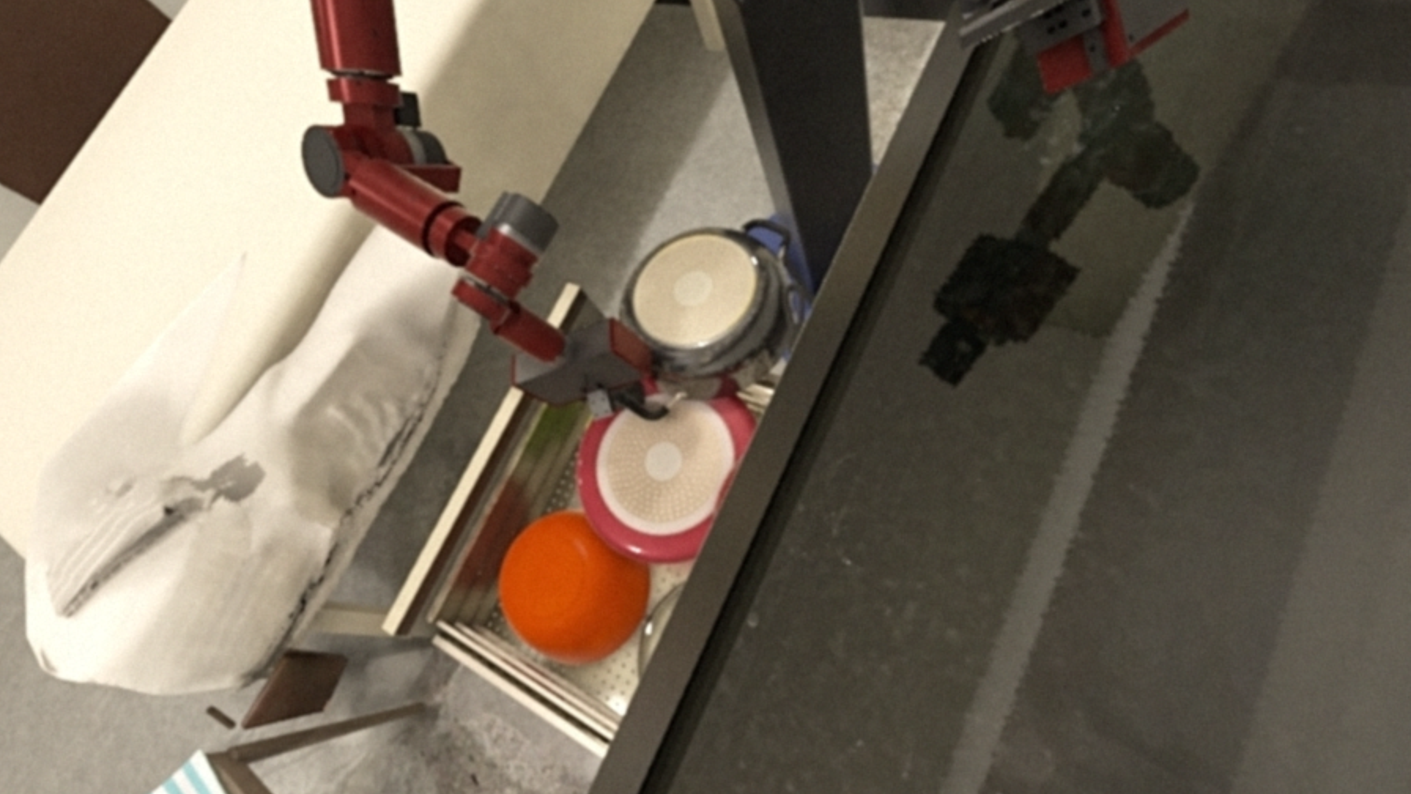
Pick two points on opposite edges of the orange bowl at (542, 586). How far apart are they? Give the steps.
Actual size ≈ 20.6 cm
Opposite edges: (513, 543), (629, 638)
Apparent size = √((629 − 513)² + (638 − 543)²) = 150 px
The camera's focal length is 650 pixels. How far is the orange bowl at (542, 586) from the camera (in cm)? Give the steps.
Depth = focal length × actual size ÷ apparent size = 650 × 20.6 ÷ 150 = 89.3 cm
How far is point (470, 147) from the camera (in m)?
1.259
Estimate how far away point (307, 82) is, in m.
1.241
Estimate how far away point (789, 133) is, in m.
1.023
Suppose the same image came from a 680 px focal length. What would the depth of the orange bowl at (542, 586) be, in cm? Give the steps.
Depth = focal length × actual size ÷ apparent size = 680 × 20.6 ÷ 150 = 93.4 cm
